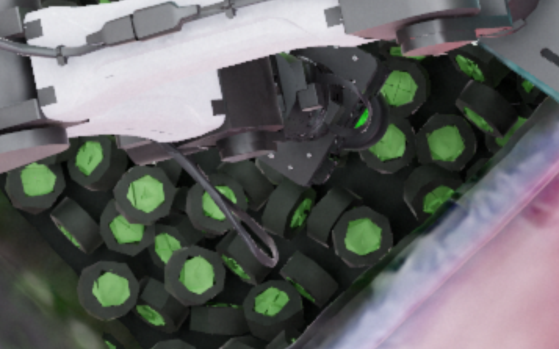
Does the point at (221, 187) lie beyond 2 m of the camera? Return a boolean.
true
Estimate the camera's range to the wheels at (108, 279).
I'd estimate 2.64 m.
Say which is nearer to the lens: the point at (121, 146) or the point at (199, 291).
The point at (121, 146), I think.
closest to cam between the point at (274, 91) and the point at (348, 193)?
The point at (274, 91) is nearer the lens.
When you look at this photo, can you tell me which of the two, the point at (495, 143) or the point at (190, 55), is positioned farther away from the camera that took it?
The point at (495, 143) is deeper.
